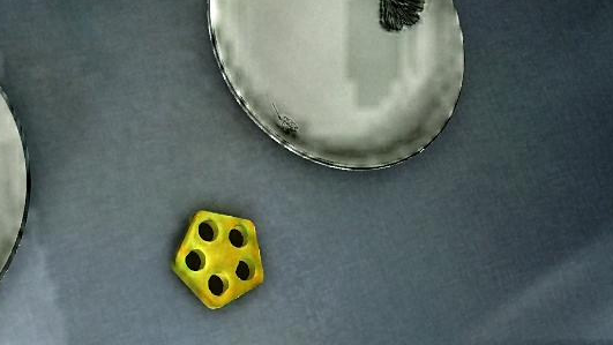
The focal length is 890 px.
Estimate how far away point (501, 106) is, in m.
0.611
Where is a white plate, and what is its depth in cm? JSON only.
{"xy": [315, 32], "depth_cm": 56.9}
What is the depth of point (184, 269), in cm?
48.8
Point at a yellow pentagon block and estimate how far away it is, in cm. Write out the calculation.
Pixel: (215, 250)
Edges: (188, 220), (251, 288)
Size in the image = sqrt((251 - 188)^2 + (288 - 220)^2) = 93 px
True size: about 5.2 cm
Distance = focal length * true size / size in the image = 890 * 5.2 / 93 = 49.8 cm
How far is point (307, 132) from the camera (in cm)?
53.9
